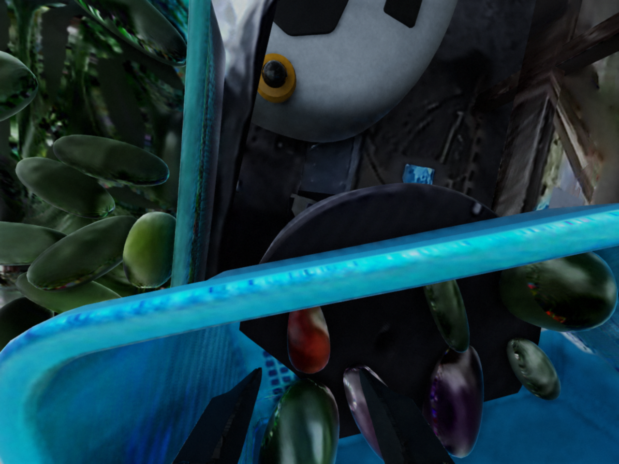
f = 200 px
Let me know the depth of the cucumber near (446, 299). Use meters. 0.160 meters.
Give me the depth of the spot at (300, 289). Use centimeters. 6.0 centimeters.
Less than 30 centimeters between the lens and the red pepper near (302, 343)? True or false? True.
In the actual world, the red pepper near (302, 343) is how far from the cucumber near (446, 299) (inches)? 4.6 inches.
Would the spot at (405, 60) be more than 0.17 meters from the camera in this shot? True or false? True.
